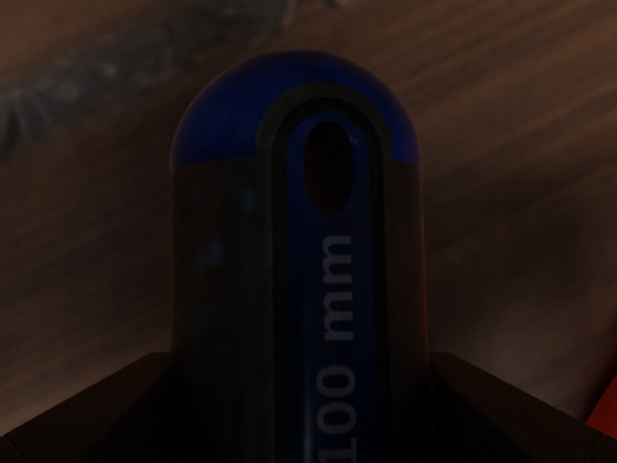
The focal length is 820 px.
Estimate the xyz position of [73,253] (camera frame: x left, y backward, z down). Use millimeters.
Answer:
(57, -197, 5)

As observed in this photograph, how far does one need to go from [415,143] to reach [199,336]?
0.119ft

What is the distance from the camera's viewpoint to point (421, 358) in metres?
0.10

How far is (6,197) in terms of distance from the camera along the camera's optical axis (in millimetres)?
197

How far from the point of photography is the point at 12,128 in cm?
19.9

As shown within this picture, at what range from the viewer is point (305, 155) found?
11.5 centimetres

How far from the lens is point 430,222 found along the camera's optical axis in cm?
20.0

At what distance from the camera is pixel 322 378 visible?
94 millimetres

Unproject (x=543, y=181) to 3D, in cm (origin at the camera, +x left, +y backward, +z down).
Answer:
(-5.8, -20.2, -1.3)

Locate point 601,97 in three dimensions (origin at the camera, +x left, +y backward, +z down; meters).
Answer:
(-0.073, -0.205, -0.034)

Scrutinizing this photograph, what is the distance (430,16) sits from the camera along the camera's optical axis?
20.6 cm

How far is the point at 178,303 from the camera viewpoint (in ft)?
0.34

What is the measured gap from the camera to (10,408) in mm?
192

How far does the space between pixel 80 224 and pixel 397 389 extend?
0.12m
